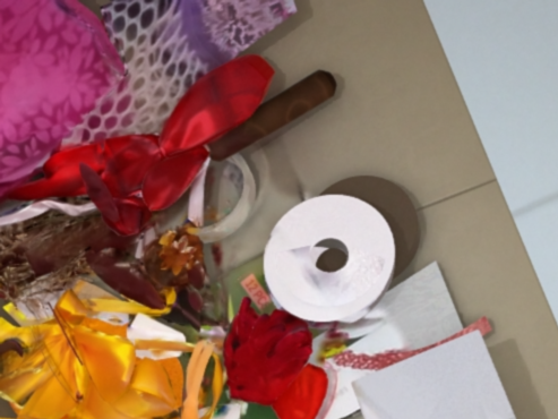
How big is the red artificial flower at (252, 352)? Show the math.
Actual span ≈ 7.2 cm
Edges: (223, 342), (302, 369)
Apparent span = √((302 - 223)² + (369 - 342)²) = 83 px
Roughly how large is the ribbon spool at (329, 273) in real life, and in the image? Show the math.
Actual span ≈ 11.4 cm
Edges: (329, 194), (329, 328)
Apparent span = 328 - 194 = 134 px
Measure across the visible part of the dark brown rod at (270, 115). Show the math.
Actual span ≈ 2.7 cm
Edges: (262, 102), (278, 128)
Apparent span = √((278 - 262)² + (128 - 102)²) = 31 px
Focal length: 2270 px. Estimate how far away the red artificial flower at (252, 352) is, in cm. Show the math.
Distance = focal length · actual span / apparent span = 2270 · 7.2 / 83 = 196.9 cm
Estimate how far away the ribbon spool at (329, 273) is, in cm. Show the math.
Distance = focal length · actual span / apparent span = 2270 · 11.4 / 134 = 193.1 cm
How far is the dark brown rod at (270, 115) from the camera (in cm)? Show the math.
Distance = focal length · actual span / apparent span = 2270 · 2.7 / 31 = 197.7 cm
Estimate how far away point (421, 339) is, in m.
1.90
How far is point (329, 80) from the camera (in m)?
1.99
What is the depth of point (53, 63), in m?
1.99
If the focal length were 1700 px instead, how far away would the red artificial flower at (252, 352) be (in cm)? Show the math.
Distance = focal length · actual span / apparent span = 1700 · 7.2 / 83 = 147.5 cm
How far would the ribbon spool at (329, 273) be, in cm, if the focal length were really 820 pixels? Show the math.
Distance = focal length · actual span / apparent span = 820 · 11.4 / 134 = 69.8 cm
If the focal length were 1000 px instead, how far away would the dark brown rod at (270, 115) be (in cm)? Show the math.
Distance = focal length · actual span / apparent span = 1000 · 2.7 / 31 = 87.1 cm
